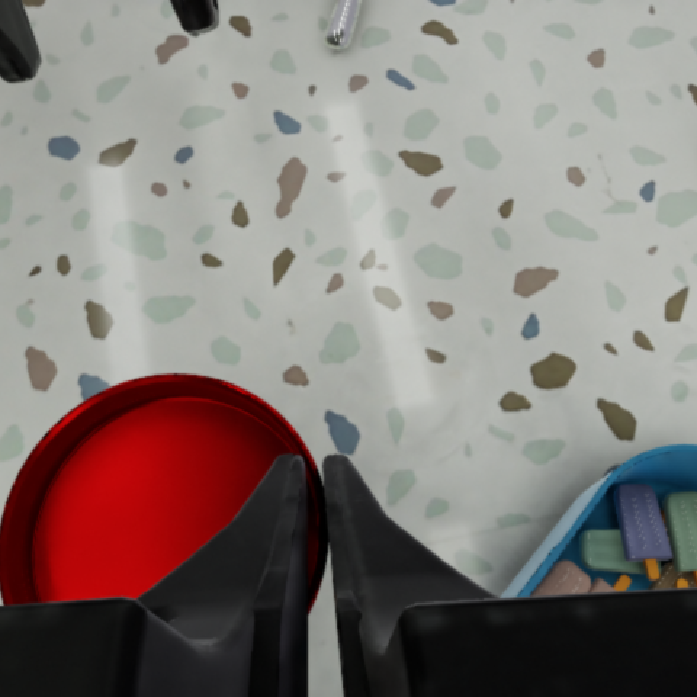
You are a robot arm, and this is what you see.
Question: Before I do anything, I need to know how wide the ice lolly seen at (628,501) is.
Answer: 16 mm

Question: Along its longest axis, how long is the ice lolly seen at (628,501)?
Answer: 34 mm

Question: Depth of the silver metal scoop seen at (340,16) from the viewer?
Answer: 353 mm

